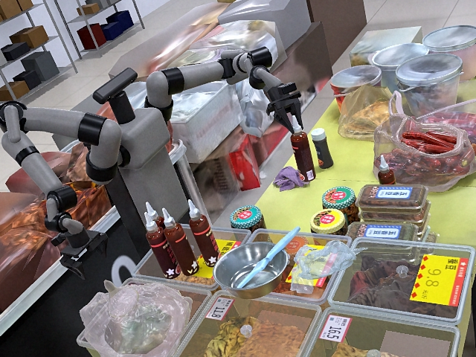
Question: For the log: distance between the purple cloth at <286, 172> and the snack tub at <379, 202>?
Answer: They're about 0.65 meters apart.

Question: Of the sauce bottle at <168, 266> and the purple cloth, which sits deeper in the scene?
Answer: The purple cloth is the more distant one.

Question: depth from camera for the snack tub at <379, 202>
Answer: Around 1.53 meters.

Question: Along whichever side is longest, how long is the snack tub at <379, 202>?
Answer: Approximately 0.19 meters.

